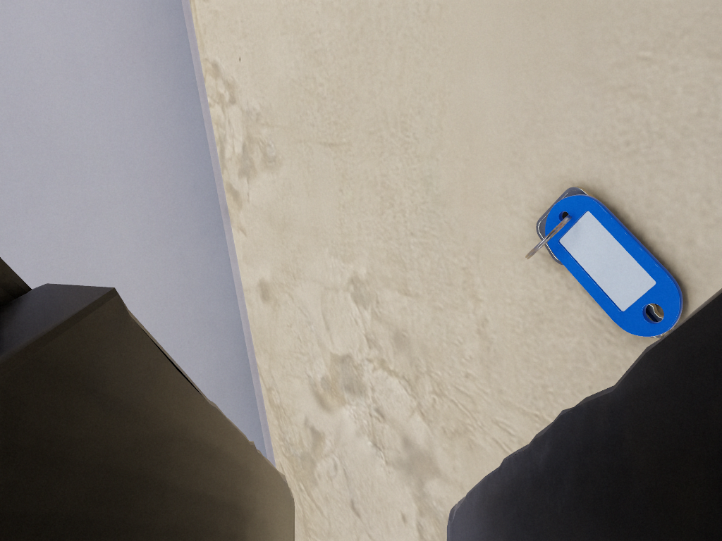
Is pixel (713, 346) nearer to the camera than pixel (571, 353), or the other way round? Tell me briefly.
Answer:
Going with pixel (713, 346).
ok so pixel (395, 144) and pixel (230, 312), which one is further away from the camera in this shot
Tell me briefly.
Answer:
The farther one is pixel (230, 312).
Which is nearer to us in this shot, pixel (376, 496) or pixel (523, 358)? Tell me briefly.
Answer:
Pixel (523, 358) is nearer the lens.
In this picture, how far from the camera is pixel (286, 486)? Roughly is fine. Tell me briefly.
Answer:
I'd estimate 0.07m.
